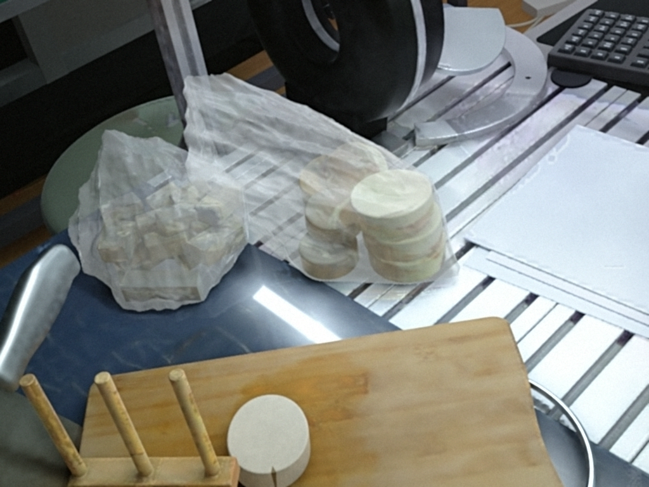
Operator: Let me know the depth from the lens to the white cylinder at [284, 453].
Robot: 0.527 m
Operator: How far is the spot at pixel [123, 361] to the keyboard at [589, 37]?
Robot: 0.638 m
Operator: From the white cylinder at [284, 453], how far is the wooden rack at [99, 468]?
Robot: 0.120 m
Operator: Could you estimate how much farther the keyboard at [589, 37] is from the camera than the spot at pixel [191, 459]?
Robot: 0.424 m
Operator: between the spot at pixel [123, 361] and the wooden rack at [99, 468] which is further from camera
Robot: The spot at pixel [123, 361]
